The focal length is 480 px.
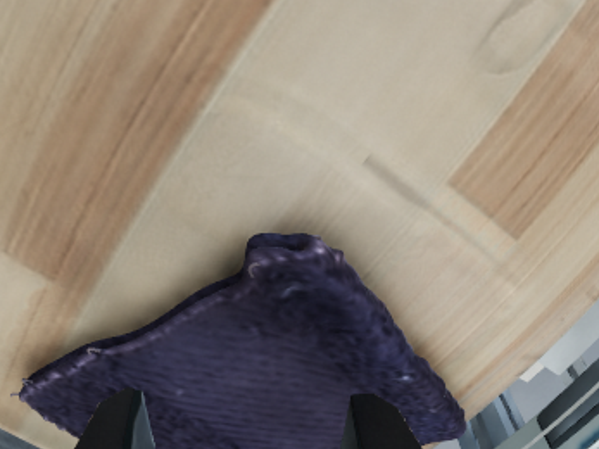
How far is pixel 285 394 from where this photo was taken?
0.445 ft

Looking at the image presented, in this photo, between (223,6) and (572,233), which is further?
(572,233)

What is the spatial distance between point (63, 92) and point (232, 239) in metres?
0.06

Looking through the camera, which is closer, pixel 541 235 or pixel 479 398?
pixel 541 235

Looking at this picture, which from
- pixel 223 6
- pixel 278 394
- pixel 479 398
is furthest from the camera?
pixel 479 398

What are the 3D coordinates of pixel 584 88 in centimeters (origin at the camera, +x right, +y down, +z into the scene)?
(7.5, -3.5, 10.8)

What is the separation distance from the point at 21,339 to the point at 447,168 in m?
0.14

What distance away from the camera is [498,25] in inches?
3.93

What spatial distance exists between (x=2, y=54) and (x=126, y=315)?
7.9cm

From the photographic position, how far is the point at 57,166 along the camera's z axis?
108 mm

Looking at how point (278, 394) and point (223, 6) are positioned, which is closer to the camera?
point (223, 6)

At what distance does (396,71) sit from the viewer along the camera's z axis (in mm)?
104

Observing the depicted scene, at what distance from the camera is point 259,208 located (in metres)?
0.12

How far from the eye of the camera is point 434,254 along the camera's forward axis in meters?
0.13

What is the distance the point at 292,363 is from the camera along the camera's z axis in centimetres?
13.0

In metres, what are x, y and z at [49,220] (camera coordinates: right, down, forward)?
(-0.065, -0.001, 0.115)

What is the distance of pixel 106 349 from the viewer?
0.410 feet

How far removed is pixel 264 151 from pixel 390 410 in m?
0.07

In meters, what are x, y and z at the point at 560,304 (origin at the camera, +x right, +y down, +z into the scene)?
(0.085, 0.026, 0.141)

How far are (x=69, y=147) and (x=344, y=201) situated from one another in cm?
6.8

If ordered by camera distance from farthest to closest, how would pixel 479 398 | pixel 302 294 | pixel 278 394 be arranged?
pixel 479 398, pixel 278 394, pixel 302 294

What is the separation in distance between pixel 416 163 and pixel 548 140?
3.7cm

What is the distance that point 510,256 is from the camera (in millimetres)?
130
